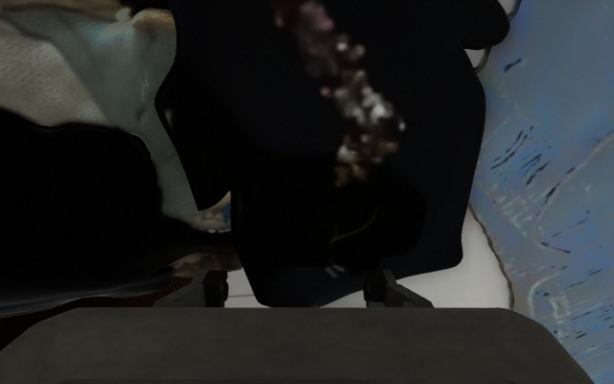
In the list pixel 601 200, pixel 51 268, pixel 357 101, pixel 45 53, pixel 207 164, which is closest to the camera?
pixel 357 101

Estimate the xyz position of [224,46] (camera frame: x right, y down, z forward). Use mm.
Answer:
(-37, -65, 148)

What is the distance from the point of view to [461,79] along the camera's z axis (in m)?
0.170

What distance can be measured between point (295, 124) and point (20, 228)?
0.666ft

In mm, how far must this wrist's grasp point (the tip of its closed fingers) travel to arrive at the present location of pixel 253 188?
60

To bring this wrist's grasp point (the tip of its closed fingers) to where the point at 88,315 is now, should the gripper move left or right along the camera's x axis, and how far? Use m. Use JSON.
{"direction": "left", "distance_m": 0.081}

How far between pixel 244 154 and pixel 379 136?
67 millimetres

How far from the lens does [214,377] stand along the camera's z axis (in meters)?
0.104

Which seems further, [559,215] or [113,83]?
[113,83]

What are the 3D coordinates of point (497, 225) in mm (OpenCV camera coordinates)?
(121, 21, 209)

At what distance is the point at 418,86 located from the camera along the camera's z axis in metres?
0.157

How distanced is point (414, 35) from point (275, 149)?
3.29 inches

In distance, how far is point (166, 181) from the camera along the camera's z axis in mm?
265

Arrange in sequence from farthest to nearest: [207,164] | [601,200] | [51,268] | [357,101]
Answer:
1. [51,268]
2. [601,200]
3. [207,164]
4. [357,101]

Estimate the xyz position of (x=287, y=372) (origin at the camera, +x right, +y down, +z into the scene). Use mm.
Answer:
(-6, 58, 105)

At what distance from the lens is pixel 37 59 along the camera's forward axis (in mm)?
220

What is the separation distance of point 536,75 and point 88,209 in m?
0.298

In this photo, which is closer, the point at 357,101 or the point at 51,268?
the point at 357,101

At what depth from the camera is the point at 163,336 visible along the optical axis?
12.1 cm

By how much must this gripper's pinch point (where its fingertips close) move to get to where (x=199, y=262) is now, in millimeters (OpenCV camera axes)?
(-139, 44, 251)

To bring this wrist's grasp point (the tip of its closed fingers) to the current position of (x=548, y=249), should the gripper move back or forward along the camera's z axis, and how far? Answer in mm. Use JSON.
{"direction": "forward", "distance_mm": 20}

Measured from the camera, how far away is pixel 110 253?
27.8 cm

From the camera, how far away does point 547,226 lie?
20.4 cm

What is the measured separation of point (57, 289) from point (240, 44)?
0.946 feet

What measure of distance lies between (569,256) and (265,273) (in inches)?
7.71

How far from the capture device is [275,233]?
7.08 inches

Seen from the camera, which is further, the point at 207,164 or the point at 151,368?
the point at 207,164
